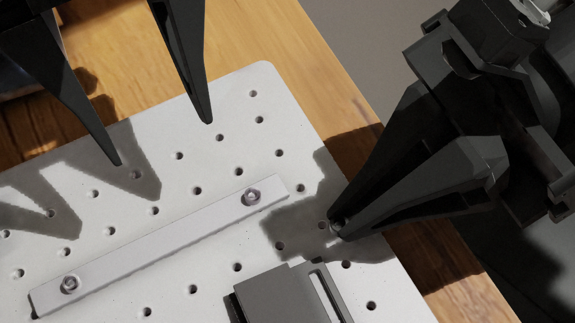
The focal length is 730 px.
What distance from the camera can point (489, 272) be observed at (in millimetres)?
946

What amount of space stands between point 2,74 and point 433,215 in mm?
267

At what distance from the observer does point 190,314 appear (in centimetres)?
36.7

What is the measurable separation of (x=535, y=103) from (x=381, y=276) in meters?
0.124

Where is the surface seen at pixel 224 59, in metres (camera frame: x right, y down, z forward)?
(-0.039, -0.064, 0.461)

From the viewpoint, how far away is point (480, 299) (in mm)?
383

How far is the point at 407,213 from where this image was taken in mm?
360

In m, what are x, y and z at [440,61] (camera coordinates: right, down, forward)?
(0.069, -0.045, 0.332)

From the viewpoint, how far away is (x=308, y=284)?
0.369 m

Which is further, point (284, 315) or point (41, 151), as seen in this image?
point (41, 151)

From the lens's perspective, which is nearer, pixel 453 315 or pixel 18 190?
pixel 453 315

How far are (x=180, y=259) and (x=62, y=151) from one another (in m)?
0.097

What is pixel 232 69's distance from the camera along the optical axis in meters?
0.457

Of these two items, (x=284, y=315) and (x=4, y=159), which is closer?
(x=284, y=315)

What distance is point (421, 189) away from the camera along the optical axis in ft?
1.071

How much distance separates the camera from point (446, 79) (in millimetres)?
329

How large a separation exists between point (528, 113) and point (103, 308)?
0.736ft
